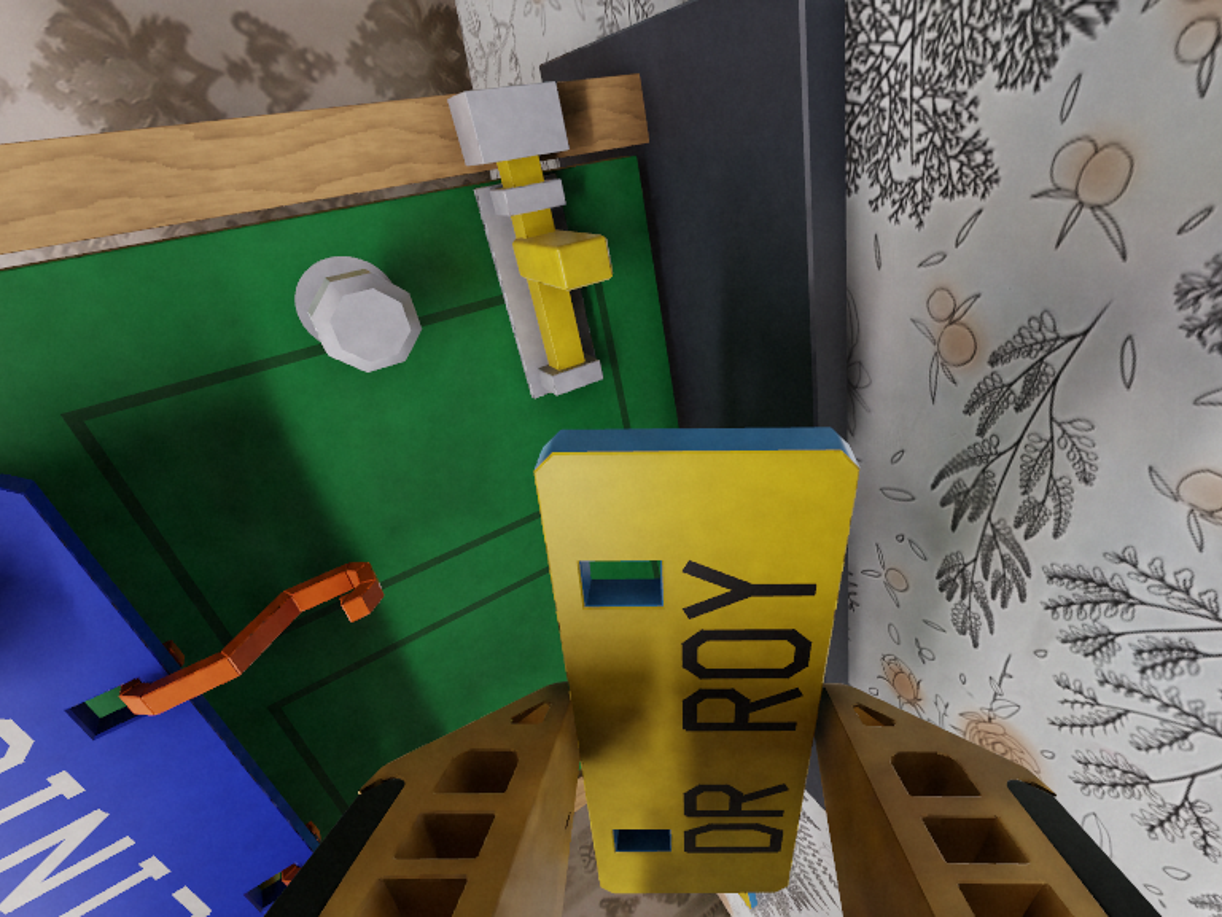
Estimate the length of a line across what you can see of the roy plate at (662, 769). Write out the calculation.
Actual span: about 4.5 cm
Edge pixels: (565, 661), (827, 659)
Span in the image = sqrt((827 - 565)^2 + (661 - 659)^2) = 262 px
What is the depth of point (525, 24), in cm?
27.3
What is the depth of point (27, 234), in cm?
13.1
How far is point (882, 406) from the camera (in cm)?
18.4
